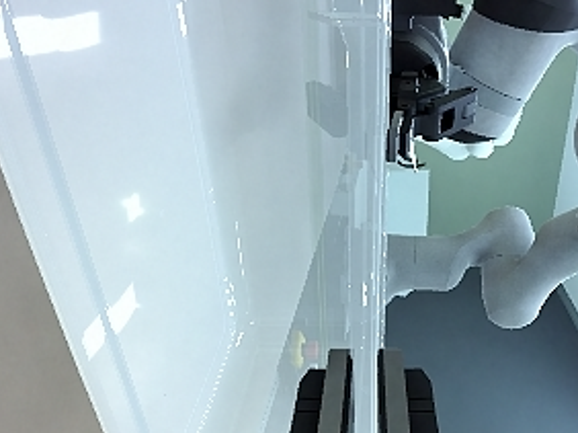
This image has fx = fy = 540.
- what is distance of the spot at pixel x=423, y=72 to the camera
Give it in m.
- 0.419 m.
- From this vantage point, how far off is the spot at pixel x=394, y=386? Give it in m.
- About 0.126 m.
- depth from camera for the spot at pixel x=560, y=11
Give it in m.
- Somewhere near 0.455 m.
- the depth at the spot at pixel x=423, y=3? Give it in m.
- Around 0.415 m.
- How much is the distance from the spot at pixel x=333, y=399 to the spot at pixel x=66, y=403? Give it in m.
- Estimated: 0.110 m.
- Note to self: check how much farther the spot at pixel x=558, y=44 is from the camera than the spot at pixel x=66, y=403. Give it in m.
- 0.290 m behind.
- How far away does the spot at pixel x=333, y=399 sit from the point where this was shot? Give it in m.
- Depth: 0.125 m.
